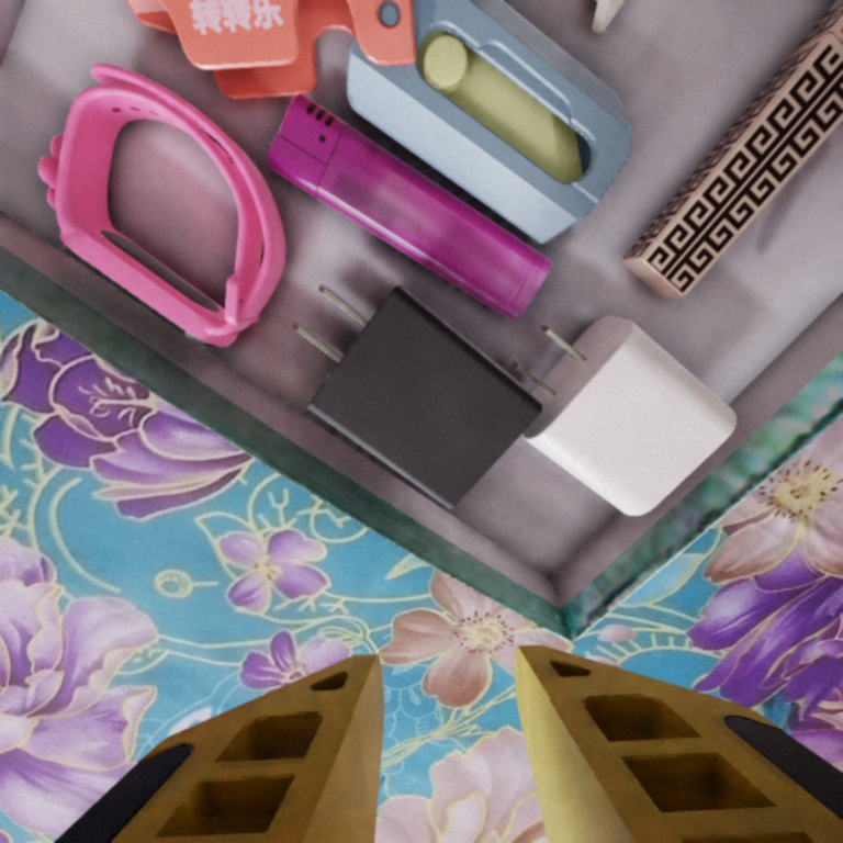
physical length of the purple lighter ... 80 millimetres.
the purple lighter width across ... 20 millimetres.
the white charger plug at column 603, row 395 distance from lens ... 114 millimetres.
